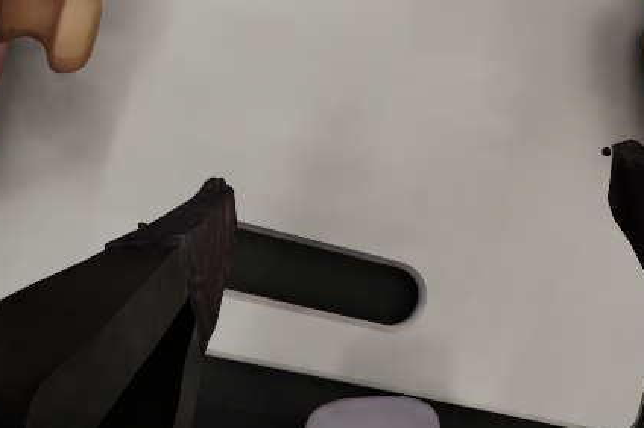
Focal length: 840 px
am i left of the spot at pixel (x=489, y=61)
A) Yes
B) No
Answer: A) Yes
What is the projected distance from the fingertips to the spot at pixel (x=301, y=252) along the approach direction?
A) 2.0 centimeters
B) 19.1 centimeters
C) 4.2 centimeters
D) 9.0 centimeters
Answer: D) 9.0 centimeters
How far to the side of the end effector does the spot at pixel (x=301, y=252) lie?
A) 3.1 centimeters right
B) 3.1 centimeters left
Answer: B) 3.1 centimeters left
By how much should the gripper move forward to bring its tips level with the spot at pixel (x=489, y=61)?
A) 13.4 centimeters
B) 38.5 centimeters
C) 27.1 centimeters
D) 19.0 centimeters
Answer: A) 13.4 centimeters
